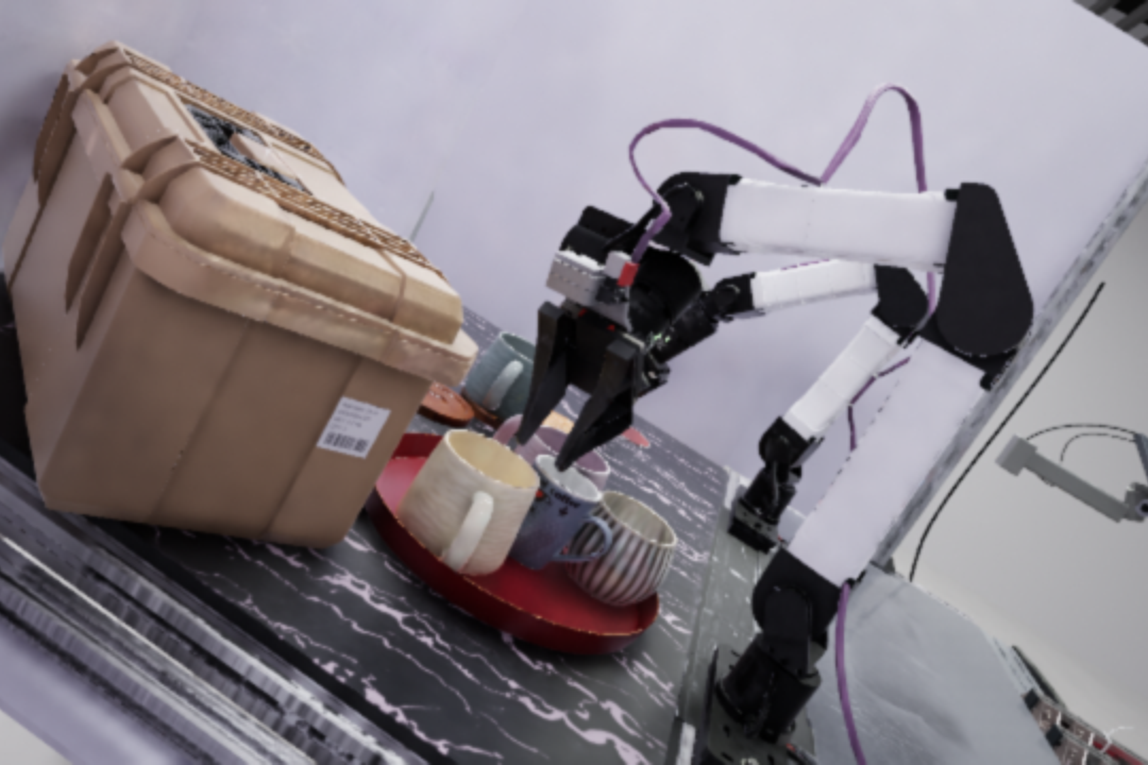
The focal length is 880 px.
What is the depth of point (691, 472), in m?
1.430
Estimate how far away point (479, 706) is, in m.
0.587
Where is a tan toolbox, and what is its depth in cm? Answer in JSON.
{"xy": [241, 307], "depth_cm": 49.7}
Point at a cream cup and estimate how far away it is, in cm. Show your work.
Pixel: (449, 513)
Endpoints: (421, 468), (518, 533)
Apparent size = √((518 - 421)² + (533 - 468)²) = 117 px
True size ≈ 9.7 cm
Depth = focal length × true size / apparent size = 880 × 9.7 / 117 = 73.0 cm
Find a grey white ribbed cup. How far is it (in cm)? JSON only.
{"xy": [634, 559], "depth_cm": 79.0}
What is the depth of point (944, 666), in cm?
121.7
